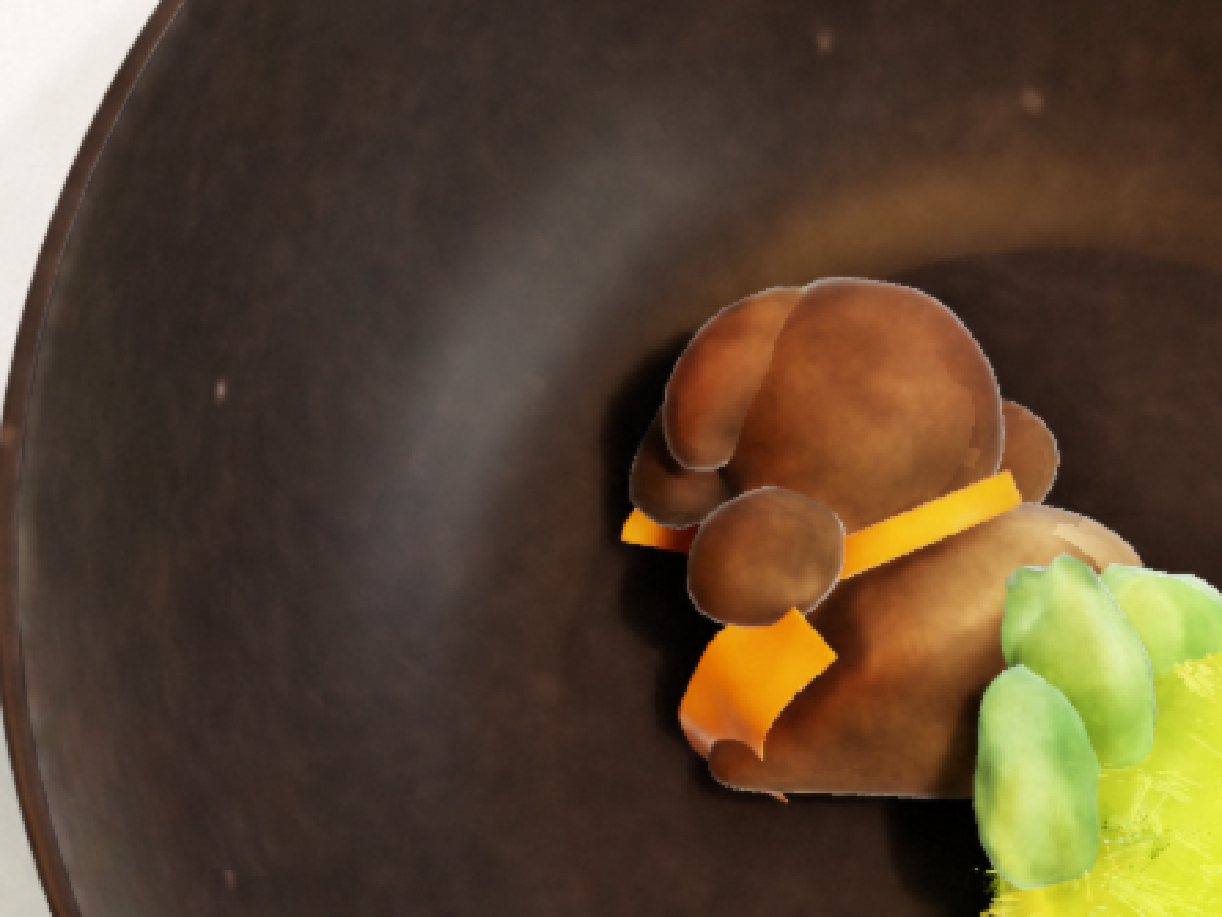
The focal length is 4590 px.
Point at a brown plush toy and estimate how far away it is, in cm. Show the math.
Pixel: (764, 454)
Edges: (689, 682), (1024, 408)
Apparent size = sqrt((1024 - 689)^2 + (682 - 408)^2) = 433 px
Physical size ≈ 3.8 cm
Depth = focal length * physical size / apparent size = 4590 * 3.8 / 433 = 40.3 cm
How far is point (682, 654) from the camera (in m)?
0.403
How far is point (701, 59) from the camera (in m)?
0.409
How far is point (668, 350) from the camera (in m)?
0.412
